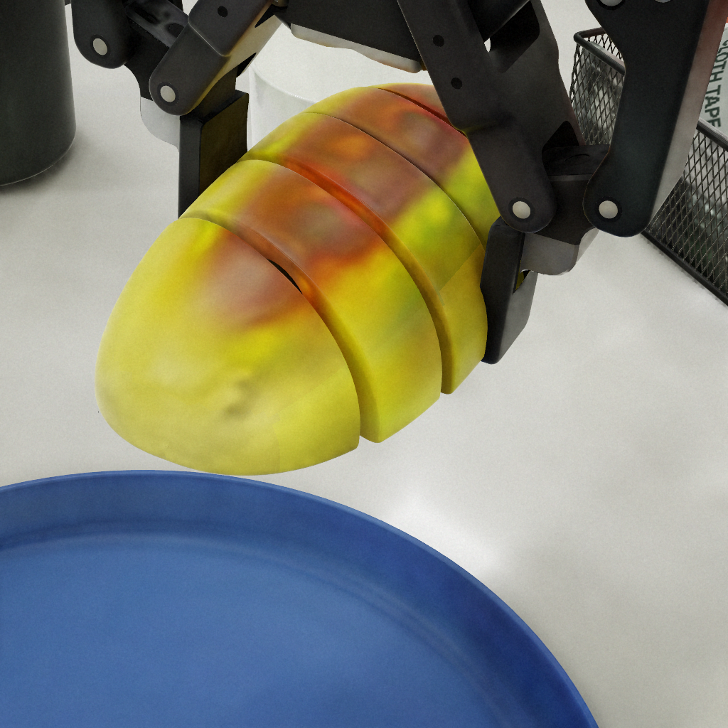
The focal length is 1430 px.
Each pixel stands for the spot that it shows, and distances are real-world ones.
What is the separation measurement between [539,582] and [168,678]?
11.5cm

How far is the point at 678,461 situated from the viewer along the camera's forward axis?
0.474 meters

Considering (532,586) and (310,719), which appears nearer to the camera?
(310,719)

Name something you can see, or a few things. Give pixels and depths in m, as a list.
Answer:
- yellow bread (301, 340): 0.287 m
- black mesh holder (724, 142): 0.518 m

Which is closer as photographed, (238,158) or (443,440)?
(238,158)

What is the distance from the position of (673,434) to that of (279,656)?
0.166 meters

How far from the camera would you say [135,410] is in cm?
28.8

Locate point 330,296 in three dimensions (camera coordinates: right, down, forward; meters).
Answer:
(-0.007, -0.014, 0.293)

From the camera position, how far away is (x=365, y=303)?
0.294m

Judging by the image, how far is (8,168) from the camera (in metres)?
0.565

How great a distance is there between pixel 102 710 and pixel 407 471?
0.430 feet

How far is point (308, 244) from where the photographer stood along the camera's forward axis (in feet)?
0.986

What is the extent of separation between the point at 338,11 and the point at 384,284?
0.057m

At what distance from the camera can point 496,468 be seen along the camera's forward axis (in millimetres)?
466

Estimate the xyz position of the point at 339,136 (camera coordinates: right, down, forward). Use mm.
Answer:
(-6, -53, 333)

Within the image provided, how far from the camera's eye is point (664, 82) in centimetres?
26.6

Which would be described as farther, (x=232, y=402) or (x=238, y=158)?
(x=238, y=158)

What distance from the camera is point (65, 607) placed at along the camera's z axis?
0.404 metres
